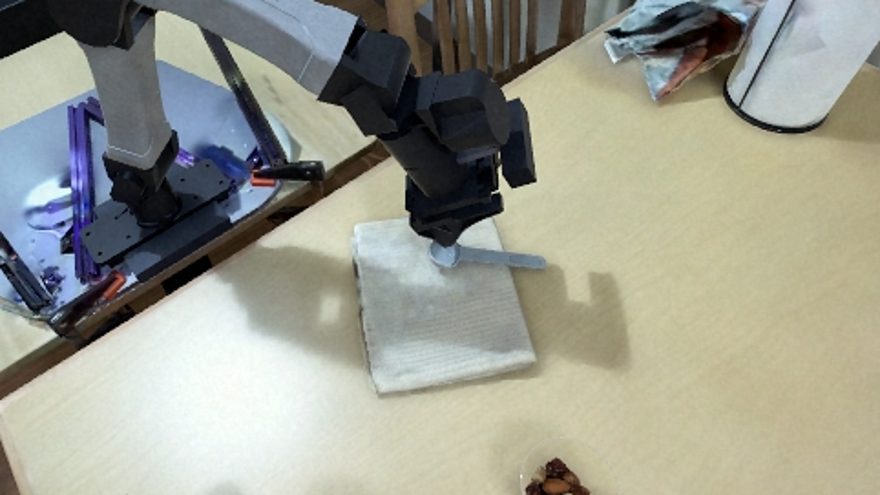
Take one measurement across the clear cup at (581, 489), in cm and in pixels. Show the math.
Real size: about 9.0 cm
Opposite edges: (520, 489), (620, 489)
Apparent size = 620 - 520 = 100 px
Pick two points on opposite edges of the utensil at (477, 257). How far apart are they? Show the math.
Real size: about 14.7 cm
Opposite edges: (429, 254), (547, 263)
Apparent size = sqrt((547 - 429)^2 + (263 - 254)^2) = 118 px
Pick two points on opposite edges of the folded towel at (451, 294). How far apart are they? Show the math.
Real size: about 18.9 cm
Opposite edges: (359, 311), (514, 283)
Apparent size = sqrt((514 - 359)^2 + (311 - 283)^2) = 158 px
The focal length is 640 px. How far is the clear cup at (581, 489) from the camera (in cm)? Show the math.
Distance from the camera = focal length * real size / apparent size = 640 * 9.0 / 100 = 57.6 cm
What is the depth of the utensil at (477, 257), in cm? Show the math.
Distance from the camera = focal length * real size / apparent size = 640 * 14.7 / 118 = 79.7 cm
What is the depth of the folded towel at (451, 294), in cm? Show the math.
Distance from the camera = focal length * real size / apparent size = 640 * 18.9 / 158 = 76.6 cm
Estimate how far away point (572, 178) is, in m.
0.889
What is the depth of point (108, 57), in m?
0.612
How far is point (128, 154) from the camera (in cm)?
73.2
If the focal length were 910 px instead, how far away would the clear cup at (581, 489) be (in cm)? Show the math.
Distance from the camera = focal length * real size / apparent size = 910 * 9.0 / 100 = 81.9 cm
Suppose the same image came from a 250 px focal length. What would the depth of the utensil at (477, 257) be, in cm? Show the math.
Distance from the camera = focal length * real size / apparent size = 250 * 14.7 / 118 = 31.1 cm
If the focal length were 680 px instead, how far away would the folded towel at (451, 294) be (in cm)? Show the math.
Distance from the camera = focal length * real size / apparent size = 680 * 18.9 / 158 = 81.3 cm
